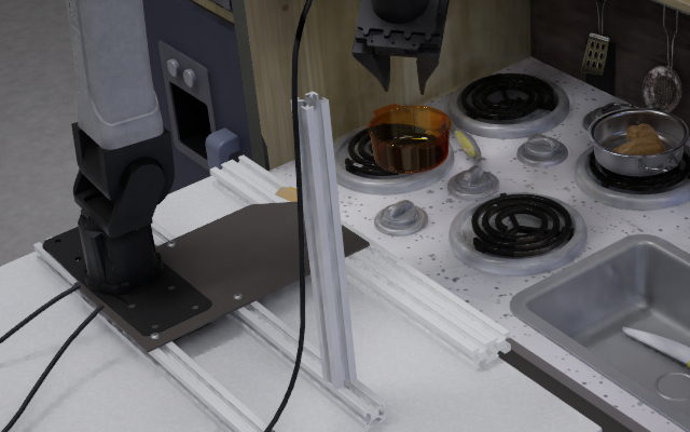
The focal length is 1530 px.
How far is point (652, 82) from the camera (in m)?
1.635
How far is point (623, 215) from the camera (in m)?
1.511
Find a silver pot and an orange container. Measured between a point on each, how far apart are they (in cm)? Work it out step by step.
Silver pot: at (677, 131), depth ≈ 156.6 cm
Orange container: at (410, 148), depth ≈ 155.1 cm
Difference across the image ≈ 27.4 cm
Depth difference = 156.6 − 155.1 = 1.5 cm
Total distance = √(difference across the image² + depth difference²) = √(27.4² + 1.5²) = 27.4 cm
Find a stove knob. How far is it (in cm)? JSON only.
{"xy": [478, 180], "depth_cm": 156.7}
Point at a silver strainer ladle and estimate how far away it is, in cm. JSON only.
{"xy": [661, 96], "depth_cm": 162.7}
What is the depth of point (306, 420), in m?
1.209
